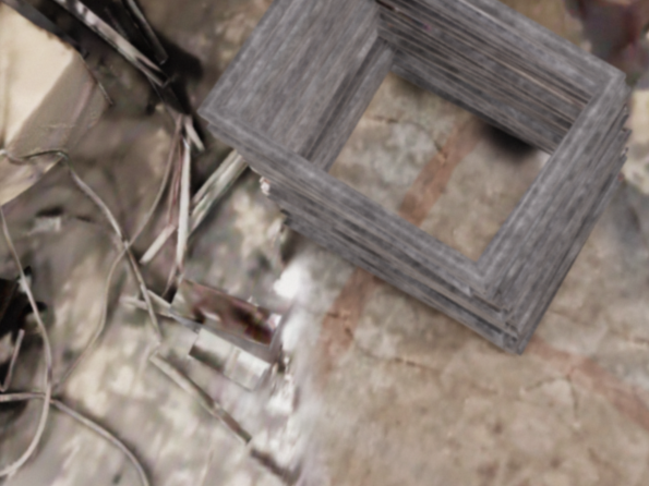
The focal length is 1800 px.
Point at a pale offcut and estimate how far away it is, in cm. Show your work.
Pixel: (242, 371)
Edge pixels: (195, 340), (263, 378)
Size in the image = sqrt((263 - 195)**2 + (378 - 340)**2) = 78 px
True size ~ 11.4 cm
Depth = focal length * true size / size in the image = 1800 * 11.4 / 78 = 263.1 cm
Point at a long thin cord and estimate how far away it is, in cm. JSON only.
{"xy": [144, 478], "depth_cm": 255.6}
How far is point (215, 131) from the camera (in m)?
2.163
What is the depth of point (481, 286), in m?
1.988
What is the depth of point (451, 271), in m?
2.016
